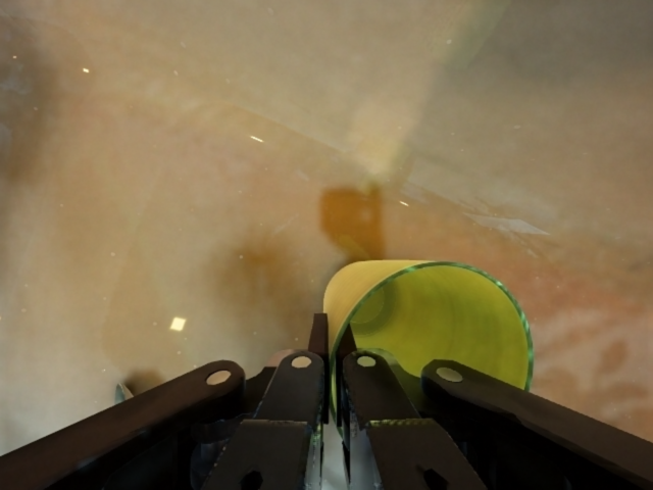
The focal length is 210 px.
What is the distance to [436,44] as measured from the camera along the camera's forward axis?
0.07 metres

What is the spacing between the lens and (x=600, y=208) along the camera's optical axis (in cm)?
12.8

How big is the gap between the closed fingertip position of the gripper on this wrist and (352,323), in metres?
0.06

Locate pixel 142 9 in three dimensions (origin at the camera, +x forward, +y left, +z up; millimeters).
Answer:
(100, 88, 113)

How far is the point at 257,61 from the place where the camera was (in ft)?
0.35

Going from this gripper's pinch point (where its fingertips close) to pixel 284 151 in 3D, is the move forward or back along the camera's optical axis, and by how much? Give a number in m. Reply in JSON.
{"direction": "forward", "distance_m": 0.044}

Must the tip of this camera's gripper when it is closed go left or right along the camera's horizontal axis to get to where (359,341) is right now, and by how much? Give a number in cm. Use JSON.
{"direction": "right", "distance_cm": 2.2}

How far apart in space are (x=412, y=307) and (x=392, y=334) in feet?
0.08

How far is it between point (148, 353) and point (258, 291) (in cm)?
8.5

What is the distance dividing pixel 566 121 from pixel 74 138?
25.8cm

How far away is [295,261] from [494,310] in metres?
0.12

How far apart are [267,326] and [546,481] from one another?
0.476ft

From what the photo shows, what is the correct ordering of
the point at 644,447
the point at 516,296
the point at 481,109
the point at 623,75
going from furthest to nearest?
1. the point at 516,296
2. the point at 481,109
3. the point at 623,75
4. the point at 644,447

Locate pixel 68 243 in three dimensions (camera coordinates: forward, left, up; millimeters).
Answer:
(133, 165, 1)

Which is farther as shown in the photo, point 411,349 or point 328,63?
point 411,349

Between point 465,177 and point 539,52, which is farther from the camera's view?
point 465,177

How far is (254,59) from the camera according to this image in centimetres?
10.6

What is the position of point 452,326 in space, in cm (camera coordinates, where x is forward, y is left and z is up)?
(10.9, -6.6, -4.3)

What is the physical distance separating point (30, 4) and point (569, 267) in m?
0.38

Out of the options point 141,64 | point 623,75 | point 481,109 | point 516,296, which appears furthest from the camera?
point 516,296

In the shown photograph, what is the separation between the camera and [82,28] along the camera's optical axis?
0.365ft

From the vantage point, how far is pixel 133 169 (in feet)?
0.45

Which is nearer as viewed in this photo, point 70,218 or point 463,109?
point 463,109

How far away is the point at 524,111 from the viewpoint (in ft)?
0.28

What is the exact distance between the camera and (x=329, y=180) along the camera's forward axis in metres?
0.15

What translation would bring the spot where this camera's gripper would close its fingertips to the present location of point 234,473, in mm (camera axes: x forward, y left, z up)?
(-74, 13, 15)

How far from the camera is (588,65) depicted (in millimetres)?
64
